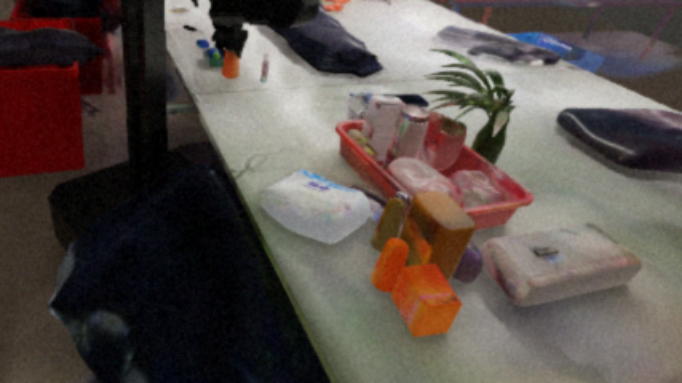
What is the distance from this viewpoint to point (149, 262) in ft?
3.193

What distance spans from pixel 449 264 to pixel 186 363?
1.694 ft

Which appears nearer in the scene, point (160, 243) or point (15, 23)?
point (160, 243)

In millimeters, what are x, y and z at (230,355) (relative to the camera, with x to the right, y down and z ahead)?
(-207, 305, 842)

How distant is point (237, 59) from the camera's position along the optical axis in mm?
1429

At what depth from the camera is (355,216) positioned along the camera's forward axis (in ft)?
3.070

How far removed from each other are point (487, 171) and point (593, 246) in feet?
0.862

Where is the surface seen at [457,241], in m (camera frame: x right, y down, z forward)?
(0.191, 0.085, 0.842)

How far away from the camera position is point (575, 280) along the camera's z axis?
93.9 centimetres

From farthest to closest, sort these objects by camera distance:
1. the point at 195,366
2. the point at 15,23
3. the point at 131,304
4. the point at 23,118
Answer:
the point at 15,23 → the point at 23,118 → the point at 131,304 → the point at 195,366

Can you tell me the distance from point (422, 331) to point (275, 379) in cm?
28.2

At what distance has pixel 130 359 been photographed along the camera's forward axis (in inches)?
32.49

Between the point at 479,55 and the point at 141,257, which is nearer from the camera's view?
the point at 141,257

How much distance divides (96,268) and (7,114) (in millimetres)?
1321

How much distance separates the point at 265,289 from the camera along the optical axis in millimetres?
938

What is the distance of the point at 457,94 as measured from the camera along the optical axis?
47.56 inches

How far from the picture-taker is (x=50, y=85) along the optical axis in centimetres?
181.1
